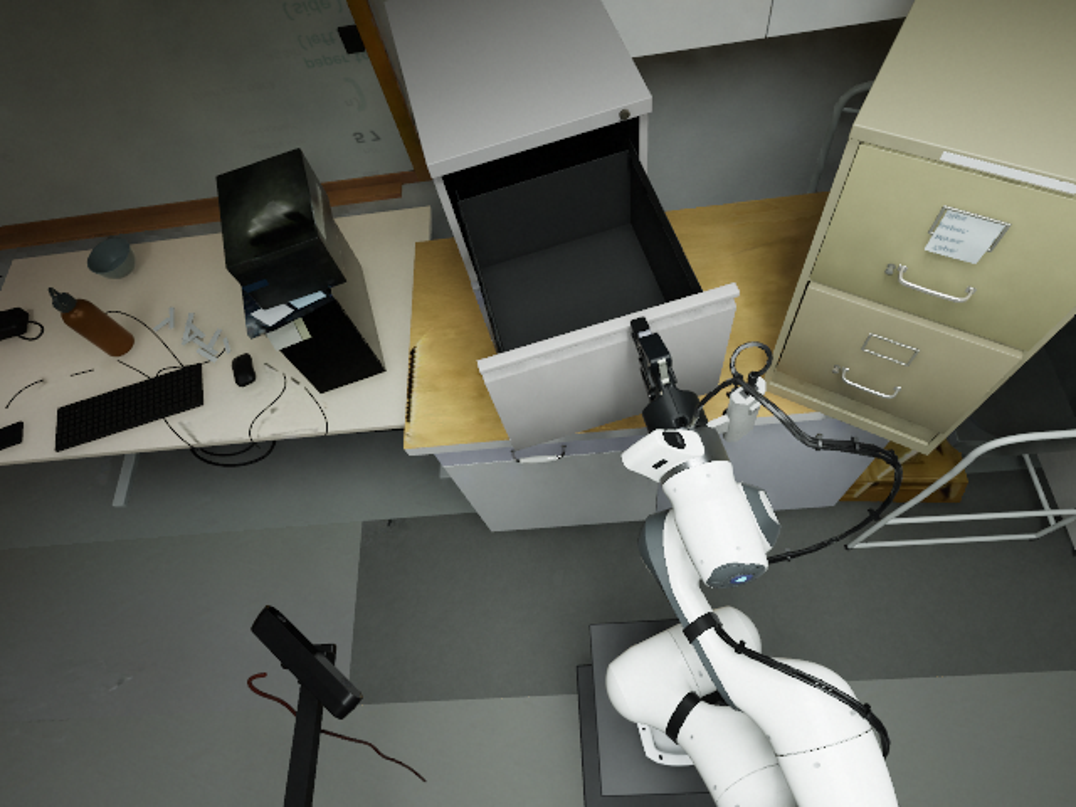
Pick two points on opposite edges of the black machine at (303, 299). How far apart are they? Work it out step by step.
Actual span ≈ 62.8 cm
Edges: (259, 161), (333, 389)
Span in the image = sqrt((333 - 259)^2 + (389 - 161)^2) = 240 px
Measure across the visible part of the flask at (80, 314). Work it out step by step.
Actual span ≈ 28.0 cm
Edges: (48, 292), (129, 349)
Span in the image = sqrt((129 - 48)^2 + (349 - 292)^2) = 99 px
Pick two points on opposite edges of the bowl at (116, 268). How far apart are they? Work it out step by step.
Actual span ≈ 16.8 cm
Edges: (87, 258), (136, 258)
Span in the image = 136 - 87 = 49 px
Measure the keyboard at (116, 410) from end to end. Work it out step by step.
Actual span ≈ 46.0 cm
Edges: (55, 430), (203, 383)
Span in the image = sqrt((203 - 55)^2 + (430 - 383)^2) = 155 px
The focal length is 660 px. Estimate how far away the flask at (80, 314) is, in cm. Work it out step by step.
Depth = focal length * actual span / span in the image = 660 * 28.0 / 99 = 186.7 cm
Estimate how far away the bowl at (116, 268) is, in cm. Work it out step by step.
Depth = focal length * actual span / span in the image = 660 * 16.8 / 49 = 226.3 cm
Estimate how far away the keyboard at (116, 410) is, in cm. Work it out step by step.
Depth = focal length * actual span / span in the image = 660 * 46.0 / 155 = 195.9 cm
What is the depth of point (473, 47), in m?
1.177
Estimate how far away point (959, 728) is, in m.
1.973
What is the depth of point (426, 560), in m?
2.423
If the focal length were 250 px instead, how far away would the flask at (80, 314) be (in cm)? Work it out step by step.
Depth = focal length * actual span / span in the image = 250 * 28.0 / 99 = 70.7 cm
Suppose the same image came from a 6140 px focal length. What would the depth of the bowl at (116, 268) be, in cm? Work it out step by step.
Depth = focal length * actual span / span in the image = 6140 * 16.8 / 49 = 2105.1 cm
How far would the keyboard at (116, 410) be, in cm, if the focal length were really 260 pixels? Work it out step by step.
Depth = focal length * actual span / span in the image = 260 * 46.0 / 155 = 77.2 cm
